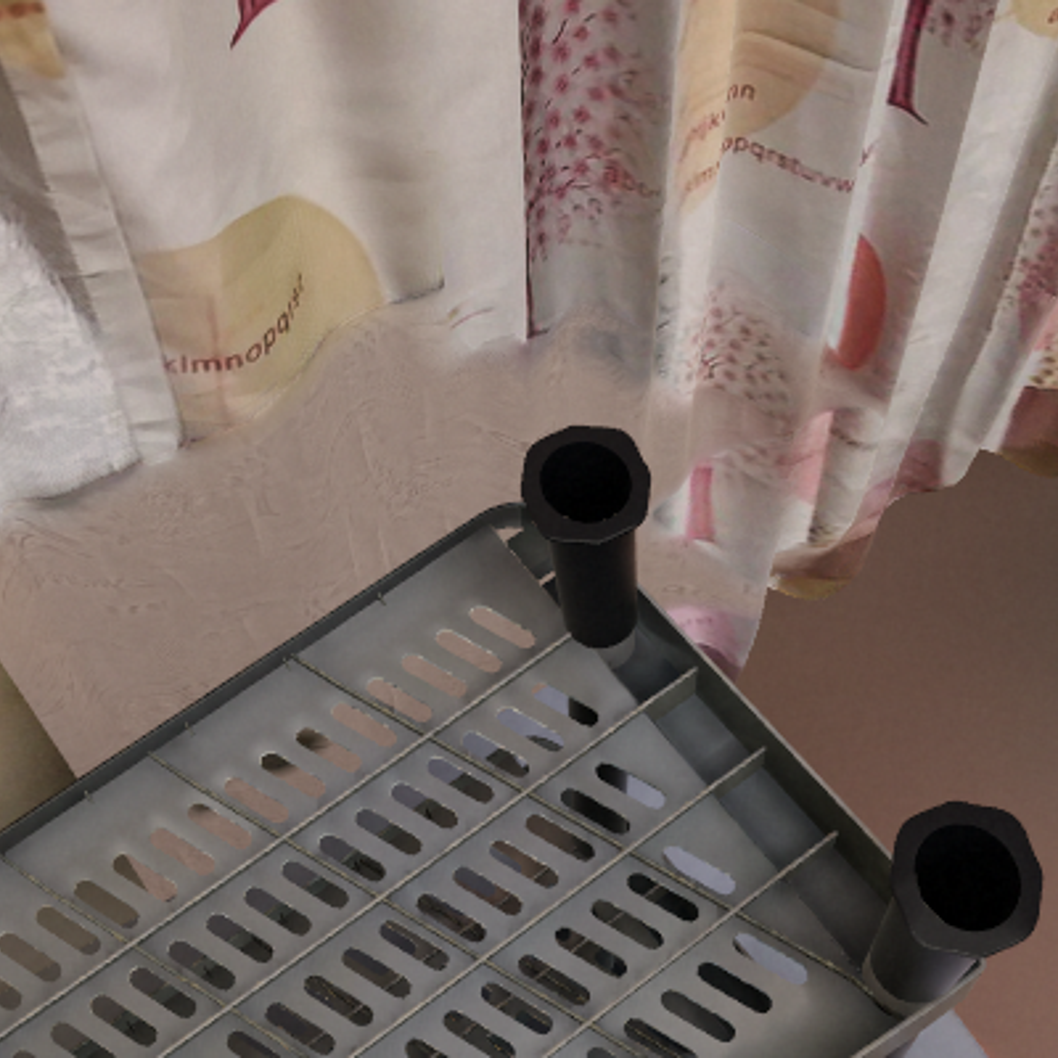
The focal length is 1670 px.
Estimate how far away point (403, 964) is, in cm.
63.8
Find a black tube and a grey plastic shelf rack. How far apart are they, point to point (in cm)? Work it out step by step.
Black tube: at (940, 897), depth ≈ 57.9 cm
Grey plastic shelf rack: at (773, 850), depth ≈ 65.7 cm
Offset in the image plane ≈ 4.0 cm
Depth offset = 65.7 - 57.9 = 7.8 cm
Total distance = √(offset in the image plane² + depth offset²) = √(4.0² + 7.8²) = 8.8 cm
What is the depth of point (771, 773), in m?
0.672
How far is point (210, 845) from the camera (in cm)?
66.3
